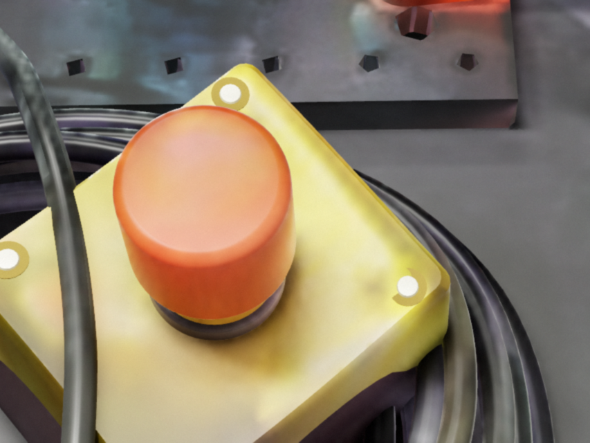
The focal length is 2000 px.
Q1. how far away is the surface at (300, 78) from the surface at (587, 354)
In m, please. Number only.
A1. 0.103

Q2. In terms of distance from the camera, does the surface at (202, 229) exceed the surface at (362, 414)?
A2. no

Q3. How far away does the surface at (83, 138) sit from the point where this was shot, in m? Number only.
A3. 0.484

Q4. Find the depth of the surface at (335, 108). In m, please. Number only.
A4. 0.515

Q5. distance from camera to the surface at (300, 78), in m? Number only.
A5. 0.516

